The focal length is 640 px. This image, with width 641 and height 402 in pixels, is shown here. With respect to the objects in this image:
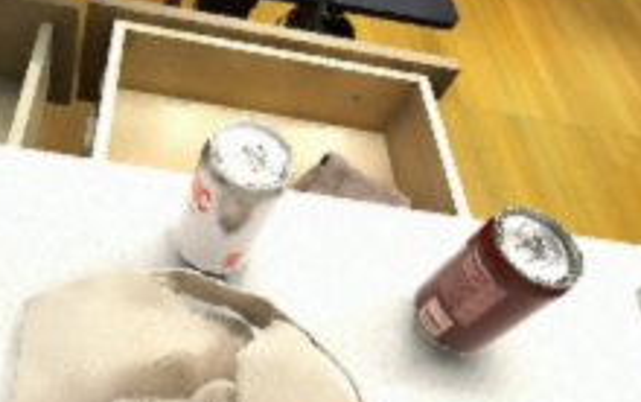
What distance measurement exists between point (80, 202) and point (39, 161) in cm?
4.7

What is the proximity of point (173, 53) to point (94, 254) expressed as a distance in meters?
0.336

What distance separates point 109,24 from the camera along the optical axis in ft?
2.153

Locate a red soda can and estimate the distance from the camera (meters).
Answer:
(490, 289), 0.426 meters

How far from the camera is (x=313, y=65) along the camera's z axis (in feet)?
2.389

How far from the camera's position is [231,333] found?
0.409 metres

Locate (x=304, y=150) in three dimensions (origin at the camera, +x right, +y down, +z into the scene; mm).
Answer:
(-24, -62, 771)

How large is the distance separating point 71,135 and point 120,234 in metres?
1.175

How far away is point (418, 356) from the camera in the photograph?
1.560ft

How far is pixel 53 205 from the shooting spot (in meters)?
0.427

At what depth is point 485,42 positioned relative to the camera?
237.9cm

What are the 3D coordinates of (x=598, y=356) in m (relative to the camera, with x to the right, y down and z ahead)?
(0.189, 0.108, 0.537)

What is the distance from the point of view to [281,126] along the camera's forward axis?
0.780 meters

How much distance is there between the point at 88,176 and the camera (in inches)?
17.80

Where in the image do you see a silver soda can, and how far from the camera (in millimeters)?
(254,158), 381 millimeters
